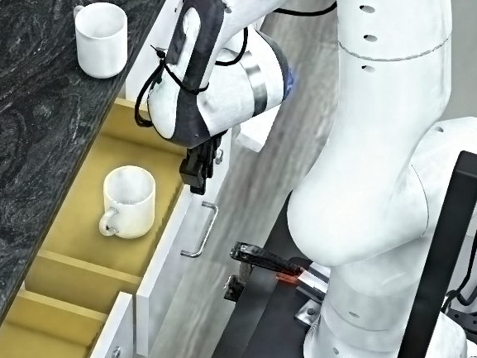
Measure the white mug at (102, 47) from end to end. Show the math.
Physical span ≈ 11.3 cm
Opposite edges: (98, 2), (106, 77)
Span in pixels = √((106 - 98)² + (77 - 2)²) = 75 px
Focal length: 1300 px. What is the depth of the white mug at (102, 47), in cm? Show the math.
Distance from the camera = focal length · physical span / span in pixels = 1300 · 11.3 / 75 = 195.9 cm
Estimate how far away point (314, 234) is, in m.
1.37
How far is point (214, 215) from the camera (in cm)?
200.9
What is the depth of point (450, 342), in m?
1.61
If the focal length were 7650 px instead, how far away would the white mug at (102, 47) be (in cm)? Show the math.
Distance from the camera = focal length · physical span / span in pixels = 7650 · 11.3 / 75 = 1152.6 cm
